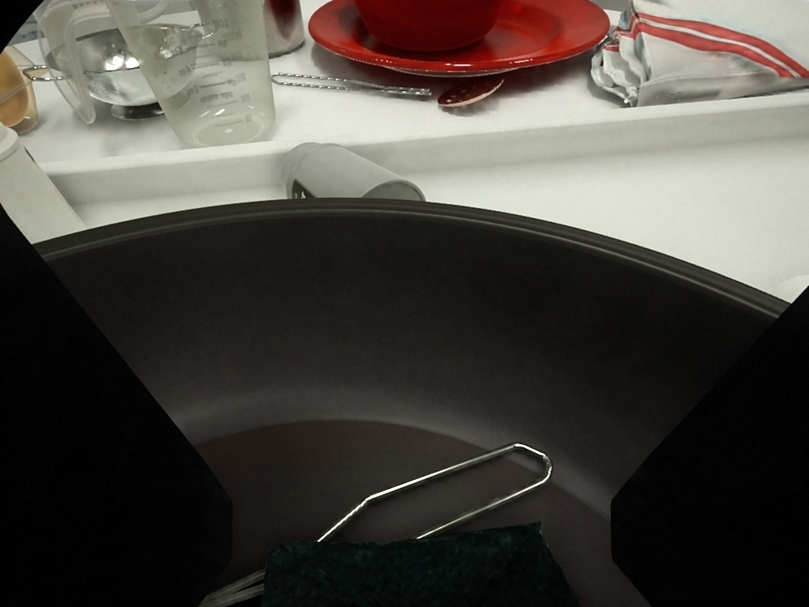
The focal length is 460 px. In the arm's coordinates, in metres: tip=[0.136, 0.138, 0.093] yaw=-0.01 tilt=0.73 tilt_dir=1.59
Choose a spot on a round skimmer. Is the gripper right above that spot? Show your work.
Round skimmer: at (484, 80)
Spot straight below the gripper: (421, 545)
Offset right in the picture ≈ 0.055 m
Offset up in the picture ≈ 0.321 m
Picture right, in the arm's axes = (cos(yaw), sin(yaw)) = (cos(-0.01), sin(-0.01)) = (1.000, -0.010)
Picture up, in the arm's axes = (-sin(yaw), cos(yaw)) = (0.010, 1.000)
Move = offset right * picture right + offset up * picture up = 0.055 * (1.000, -0.010) + 0.321 * (0.010, 1.000) = (0.058, 0.320) m
Goal = tip + move = (0.136, 0.138) + (0.058, 0.320) = (0.194, 0.458) m
Length of the move = sqrt(0.058^2 + 0.320^2) = 0.325 m
Lined up (within 0.02 m)? 0.325 >= 0.02, so no
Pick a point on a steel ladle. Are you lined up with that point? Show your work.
Steel ladle: at (483, 508)
Spot straight below the gripper: (421, 545)
Offset right in the picture ≈ 0.017 m
Offset up in the picture ≈ 0.014 m
Picture right, in the arm's axes = (cos(yaw), sin(yaw)) = (cos(-0.01), sin(-0.01)) = (1.000, -0.010)
Picture up, in the arm's axes = (-sin(yaw), cos(yaw)) = (0.010, 1.000)
Move = offset right * picture right + offset up * picture up = 0.017 * (1.000, -0.010) + 0.014 * (0.010, 1.000) = (0.017, 0.014) m
Goal = tip + move = (0.136, 0.138) + (0.017, 0.014) = (0.153, 0.152) m
Length of the move = sqrt(0.017^2 + 0.014^2) = 0.022 m
Lined up (within 0.02 m)? 0.022 >= 0.02, so no
